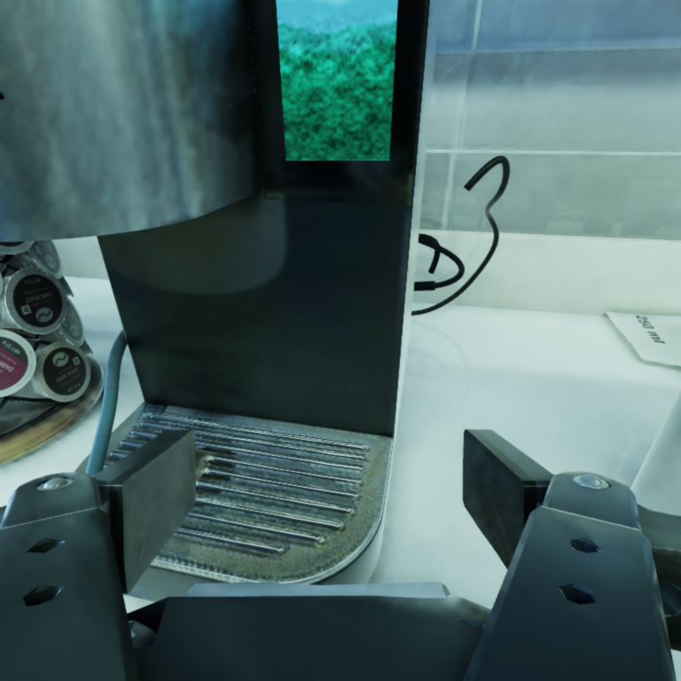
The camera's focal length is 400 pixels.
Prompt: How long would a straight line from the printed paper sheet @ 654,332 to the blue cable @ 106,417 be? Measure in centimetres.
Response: They're about 58.6 cm apart.

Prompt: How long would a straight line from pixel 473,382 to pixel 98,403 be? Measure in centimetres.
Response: They're about 37.0 cm apart.

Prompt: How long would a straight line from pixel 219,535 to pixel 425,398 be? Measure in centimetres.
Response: They're about 23.4 cm apart.

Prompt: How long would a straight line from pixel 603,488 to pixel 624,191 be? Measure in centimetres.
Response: They're about 57.6 cm apart.

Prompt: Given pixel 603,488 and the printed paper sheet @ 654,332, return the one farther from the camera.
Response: The printed paper sheet @ 654,332, it's more distant.

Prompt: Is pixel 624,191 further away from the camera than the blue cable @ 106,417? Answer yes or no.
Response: yes

